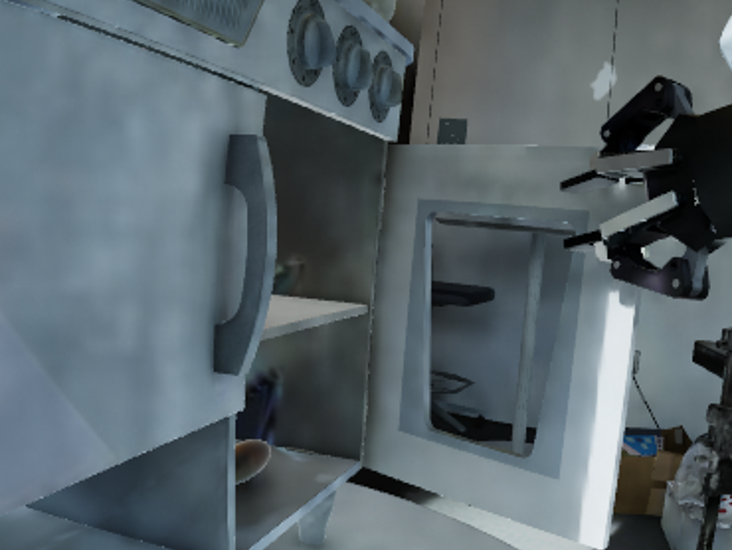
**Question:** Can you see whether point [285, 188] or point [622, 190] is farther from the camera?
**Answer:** point [285, 188]

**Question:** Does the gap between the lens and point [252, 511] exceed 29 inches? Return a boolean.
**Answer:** False

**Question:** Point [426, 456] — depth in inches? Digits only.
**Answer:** 25.3

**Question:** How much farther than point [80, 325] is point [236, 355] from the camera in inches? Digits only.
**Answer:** 4.0

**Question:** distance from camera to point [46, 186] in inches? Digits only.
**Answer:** 10.8

